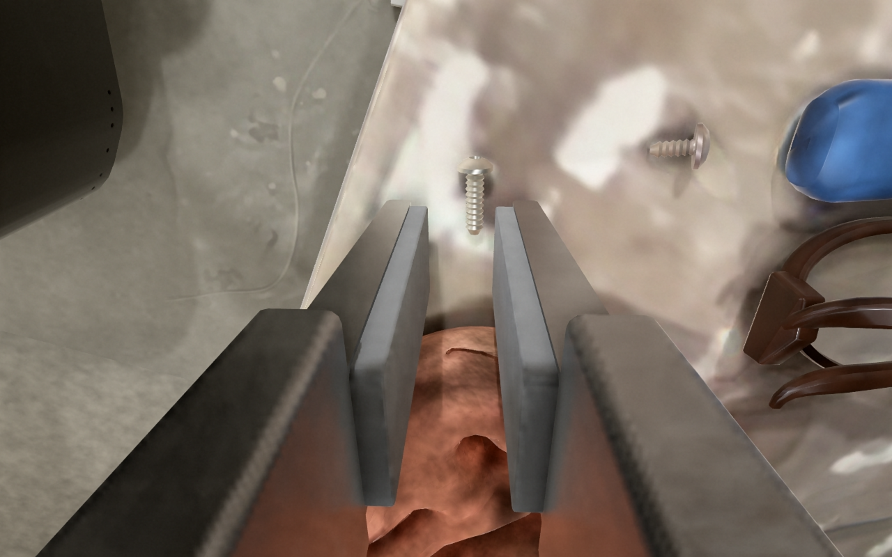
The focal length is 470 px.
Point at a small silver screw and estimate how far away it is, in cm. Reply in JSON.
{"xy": [477, 166], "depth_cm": 8.5}
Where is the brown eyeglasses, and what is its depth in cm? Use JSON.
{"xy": [842, 308], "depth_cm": 8.7}
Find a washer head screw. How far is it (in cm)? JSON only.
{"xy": [701, 144], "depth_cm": 8.5}
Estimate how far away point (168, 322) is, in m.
0.991
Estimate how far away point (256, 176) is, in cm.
88.3
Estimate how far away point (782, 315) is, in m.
0.097
